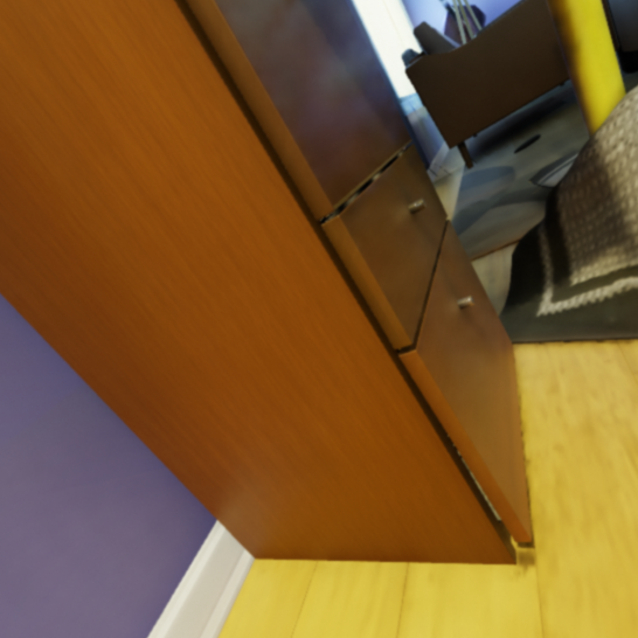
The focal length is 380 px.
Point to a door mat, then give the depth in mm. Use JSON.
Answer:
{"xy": [636, 252], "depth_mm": 562}

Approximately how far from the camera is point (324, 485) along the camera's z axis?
1.356ft

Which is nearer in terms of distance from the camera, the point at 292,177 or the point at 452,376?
the point at 292,177

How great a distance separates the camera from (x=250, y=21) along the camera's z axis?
0.256m

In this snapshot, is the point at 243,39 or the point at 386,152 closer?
the point at 243,39

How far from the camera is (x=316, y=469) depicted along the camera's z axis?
403 millimetres

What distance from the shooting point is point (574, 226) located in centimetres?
69.3

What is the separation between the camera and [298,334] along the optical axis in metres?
0.318

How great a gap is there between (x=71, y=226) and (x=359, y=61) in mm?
353

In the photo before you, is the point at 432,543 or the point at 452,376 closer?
the point at 452,376

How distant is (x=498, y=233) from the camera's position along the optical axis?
1.150m

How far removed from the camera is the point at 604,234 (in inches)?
24.77

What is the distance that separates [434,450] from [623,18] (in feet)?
6.981

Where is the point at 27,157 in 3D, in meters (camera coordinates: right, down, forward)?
(-0.240, -0.132, 0.322)

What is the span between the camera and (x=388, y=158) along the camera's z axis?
0.416 m

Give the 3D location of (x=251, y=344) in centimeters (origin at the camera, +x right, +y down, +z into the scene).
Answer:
(-6.0, 2.4, 34.2)

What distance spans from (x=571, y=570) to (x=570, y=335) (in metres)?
0.367

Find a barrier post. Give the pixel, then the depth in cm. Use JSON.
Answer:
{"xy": [580, 1], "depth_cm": 60.6}

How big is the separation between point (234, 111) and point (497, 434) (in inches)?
14.78
